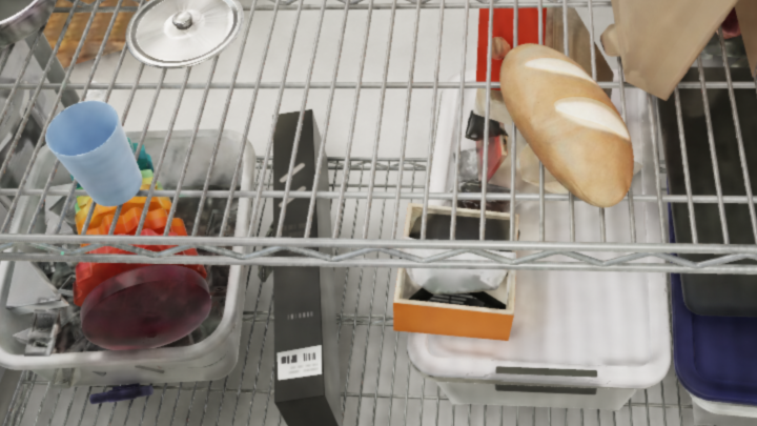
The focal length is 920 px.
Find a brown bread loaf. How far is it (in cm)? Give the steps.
Pixel: (594, 147)
Endpoints: (533, 150), (606, 94)
Span in the image = √((606 − 533)² + (150 − 94)²) = 92 px
Physical span ≈ 6.2 cm
Distance from the camera = focal length × physical span ÷ span in the image = 920 × 6.2 ÷ 92 = 62.0 cm
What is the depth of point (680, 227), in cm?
104.3
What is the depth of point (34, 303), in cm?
114.2
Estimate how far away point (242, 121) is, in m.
1.670
